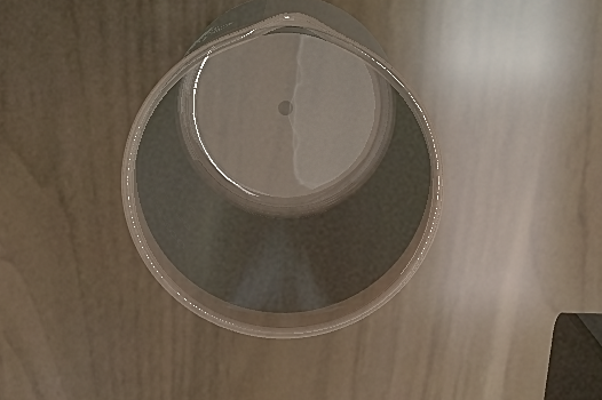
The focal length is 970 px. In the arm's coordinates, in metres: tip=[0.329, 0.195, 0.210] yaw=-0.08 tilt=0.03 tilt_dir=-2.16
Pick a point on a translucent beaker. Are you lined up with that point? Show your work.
Translucent beaker: pixel (292, 197)
Spot straight below the gripper: (281, 125)
Gap right in the image: about 0.004 m
Gap up in the image: about -0.024 m
Image right, in the arm's axes = (cos(yaw), sin(yaw)) = (cos(-0.08), sin(-0.08)) = (0.997, -0.080)
Image up, in the arm's axes = (-sin(yaw), cos(yaw)) = (0.080, 0.997)
Move = gap right * image right + gap up * image up = 0.004 * (0.997, -0.080) + (-0.024) * (0.080, 0.997) = (0.002, -0.024) m
Goal = tip + move = (0.329, 0.195) + (0.002, -0.024) = (0.331, 0.171) m
Length of the move = sqrt(0.002^2 + (-0.024)^2) = 0.024 m
Lined up (within 0.02 m)? 0.024 >= 0.02, so no
